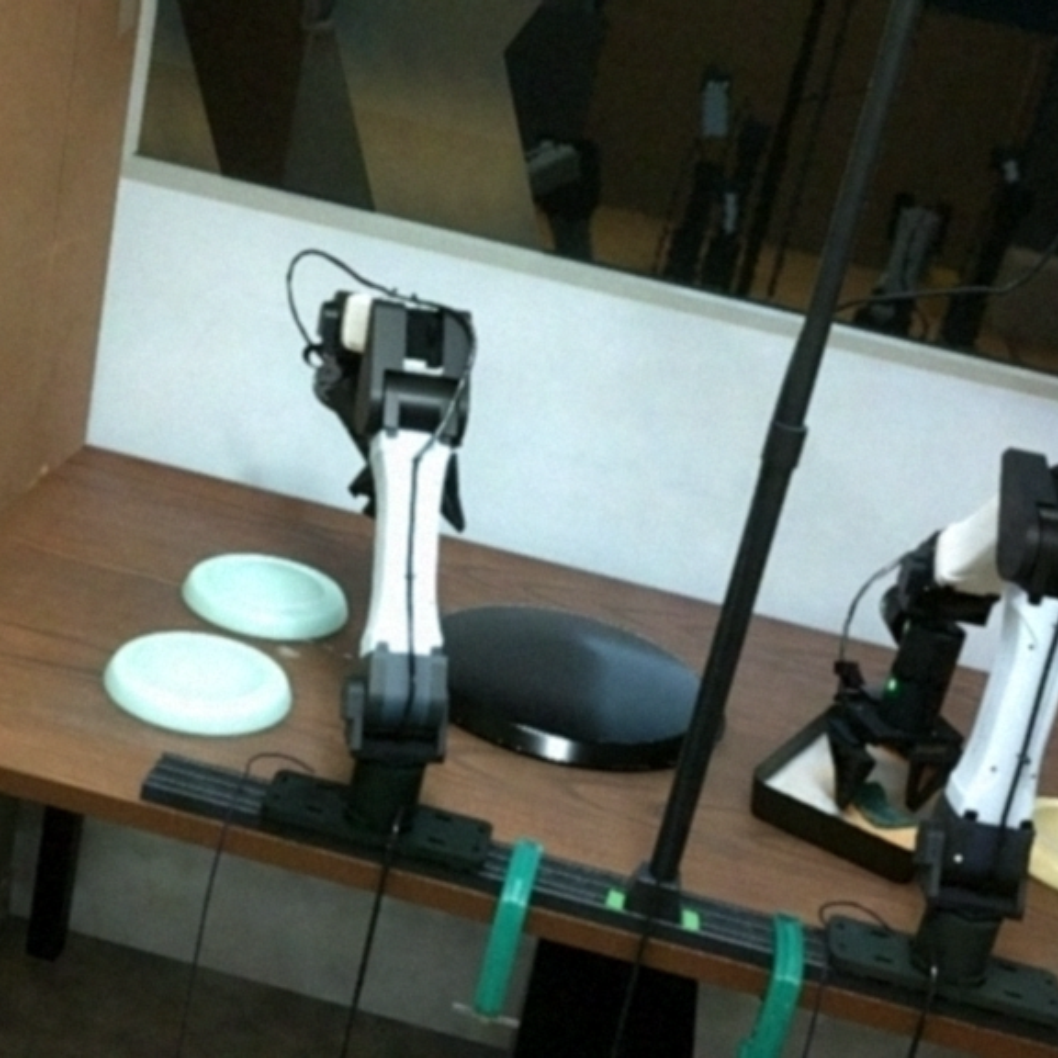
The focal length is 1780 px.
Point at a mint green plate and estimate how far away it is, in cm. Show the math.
Pixel: (179, 693)
Edges: (105, 670), (290, 696)
Apparent size = sqrt((290 - 105)^2 + (696 - 670)^2) = 187 px
True size: about 18.0 cm
Depth = focal length * true size / apparent size = 1780 * 18.0 / 187 = 171.3 cm
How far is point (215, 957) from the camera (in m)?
2.554
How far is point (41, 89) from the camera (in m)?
1.872
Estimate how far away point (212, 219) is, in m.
2.195
